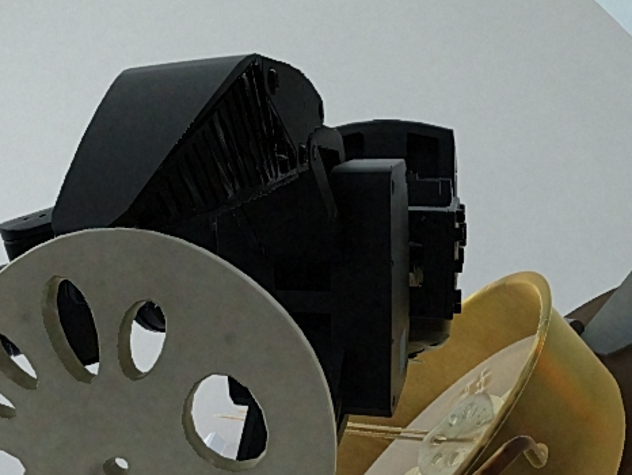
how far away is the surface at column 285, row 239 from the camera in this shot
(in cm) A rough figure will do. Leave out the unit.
20
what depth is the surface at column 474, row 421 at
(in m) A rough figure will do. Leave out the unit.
0.47
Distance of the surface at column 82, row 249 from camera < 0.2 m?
Yep
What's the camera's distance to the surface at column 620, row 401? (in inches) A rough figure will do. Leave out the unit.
16
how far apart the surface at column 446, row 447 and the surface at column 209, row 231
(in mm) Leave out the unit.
272
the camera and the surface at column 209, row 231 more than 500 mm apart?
Nope
